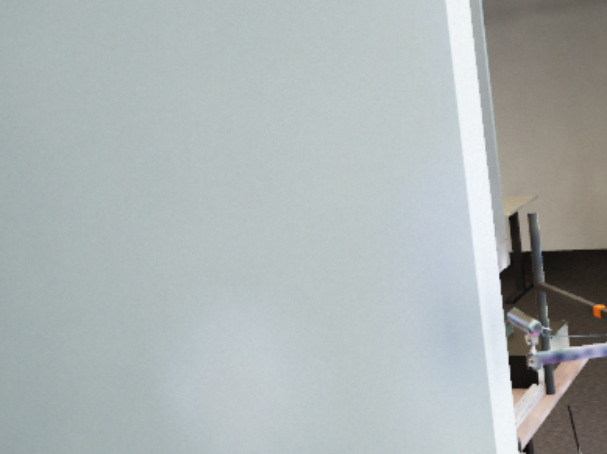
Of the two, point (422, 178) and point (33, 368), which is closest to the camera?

Point (422, 178).

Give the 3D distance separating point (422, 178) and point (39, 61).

0.95 meters.

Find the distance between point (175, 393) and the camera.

2.17 meters.

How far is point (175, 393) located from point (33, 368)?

0.44 meters.

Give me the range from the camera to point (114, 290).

2.19 meters.

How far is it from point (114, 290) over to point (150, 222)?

0.21 meters.

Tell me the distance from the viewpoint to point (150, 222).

2.10 meters.

